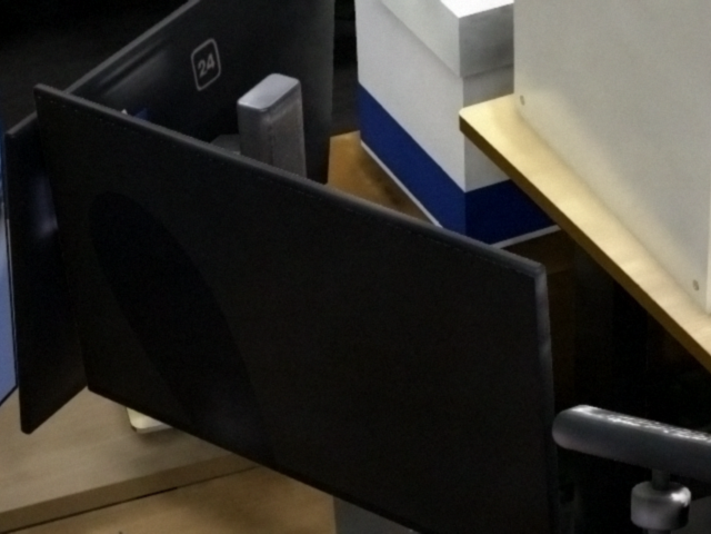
(1) In this picture, how far from the camera is point (x=430, y=183) (centimeters)?
Solution: Approximately 320 centimeters.
(2) Find the distance between point (x=499, y=282) and the camera. (in centimeters)
Solution: Somewhere near 217 centimeters.
(3) Let me know the depth of the desk monitor at (x=326, y=299). (in centimeters)
Solution: Somewhere near 232 centimeters.
(4) How far off is point (x=698, y=146) from whoever took this picture (centimeters)?
Solution: Roughly 233 centimeters from the viewpoint.
(5) Would point (x=668, y=139) be more than 510 centimeters from the camera in this shot?
Solution: No.
(6) please estimate depth for point (x=578, y=218)
(in centimeters)
Solution: Point (x=578, y=218) sits about 254 centimeters away.
